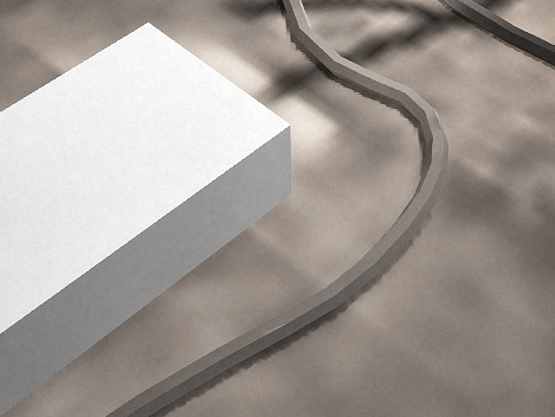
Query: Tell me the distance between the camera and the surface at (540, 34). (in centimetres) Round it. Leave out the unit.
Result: 37
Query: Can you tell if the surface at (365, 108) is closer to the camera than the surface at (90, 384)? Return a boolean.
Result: False
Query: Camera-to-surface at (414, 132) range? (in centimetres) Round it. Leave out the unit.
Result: 34
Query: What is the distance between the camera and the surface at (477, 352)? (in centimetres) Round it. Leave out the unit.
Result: 29
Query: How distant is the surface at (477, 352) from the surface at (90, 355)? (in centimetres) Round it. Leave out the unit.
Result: 10
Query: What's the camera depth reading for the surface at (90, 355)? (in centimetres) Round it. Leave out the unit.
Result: 29
